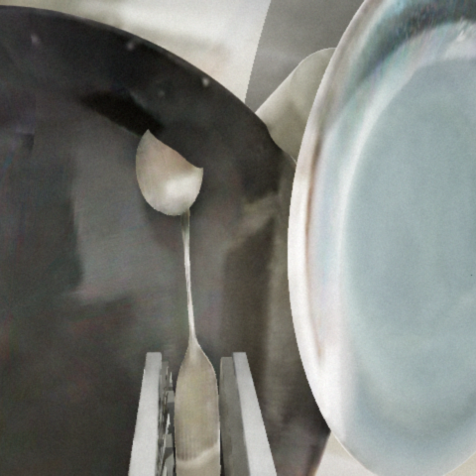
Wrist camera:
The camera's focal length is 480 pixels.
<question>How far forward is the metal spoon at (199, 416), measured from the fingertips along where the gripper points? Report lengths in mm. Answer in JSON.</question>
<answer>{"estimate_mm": 22}</answer>
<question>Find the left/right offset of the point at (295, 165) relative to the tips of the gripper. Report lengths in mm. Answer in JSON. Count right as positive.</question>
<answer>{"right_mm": 41}</answer>
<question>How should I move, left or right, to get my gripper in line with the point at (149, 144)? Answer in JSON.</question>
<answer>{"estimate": "left"}</answer>
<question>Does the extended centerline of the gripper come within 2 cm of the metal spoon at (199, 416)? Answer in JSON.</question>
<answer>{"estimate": false}</answer>
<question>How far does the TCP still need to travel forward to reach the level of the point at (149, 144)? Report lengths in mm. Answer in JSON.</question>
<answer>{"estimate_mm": 118}</answer>
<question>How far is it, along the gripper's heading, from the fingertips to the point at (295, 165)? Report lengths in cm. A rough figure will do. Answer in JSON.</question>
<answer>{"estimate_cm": 8}</answer>
